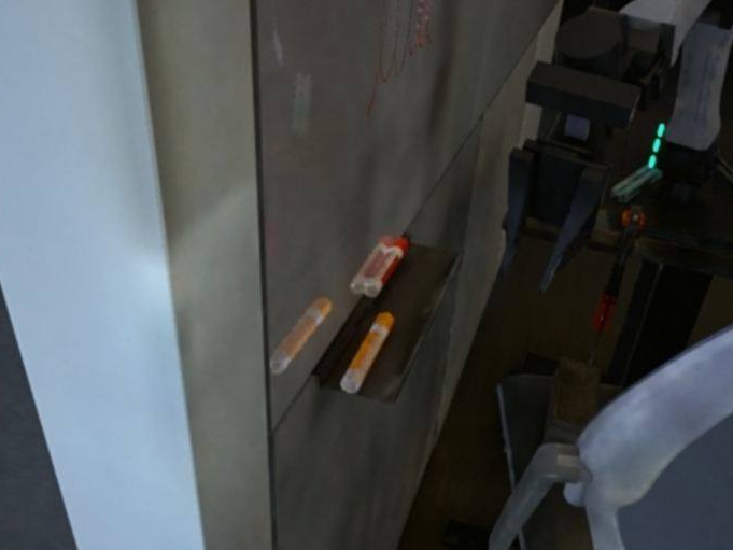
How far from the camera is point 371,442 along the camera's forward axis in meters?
0.948

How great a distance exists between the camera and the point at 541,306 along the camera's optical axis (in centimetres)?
244.0

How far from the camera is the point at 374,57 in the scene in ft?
1.980

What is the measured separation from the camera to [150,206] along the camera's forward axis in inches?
13.27

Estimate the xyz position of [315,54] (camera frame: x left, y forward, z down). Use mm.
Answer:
(34, 480, -149)

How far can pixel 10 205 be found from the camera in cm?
37.1

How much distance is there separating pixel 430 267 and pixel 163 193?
0.517m

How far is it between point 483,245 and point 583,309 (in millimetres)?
748

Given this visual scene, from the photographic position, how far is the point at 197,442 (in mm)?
421

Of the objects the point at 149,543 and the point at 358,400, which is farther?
the point at 358,400

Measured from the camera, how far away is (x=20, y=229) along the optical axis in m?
0.377

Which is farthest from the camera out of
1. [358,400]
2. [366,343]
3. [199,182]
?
[358,400]

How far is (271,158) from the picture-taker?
0.445 metres

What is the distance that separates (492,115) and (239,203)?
113.6 cm

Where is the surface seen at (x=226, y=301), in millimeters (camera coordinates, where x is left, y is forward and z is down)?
(85, 423, 17)

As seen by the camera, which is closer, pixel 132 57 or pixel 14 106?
pixel 132 57

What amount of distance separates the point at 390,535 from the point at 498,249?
1332mm
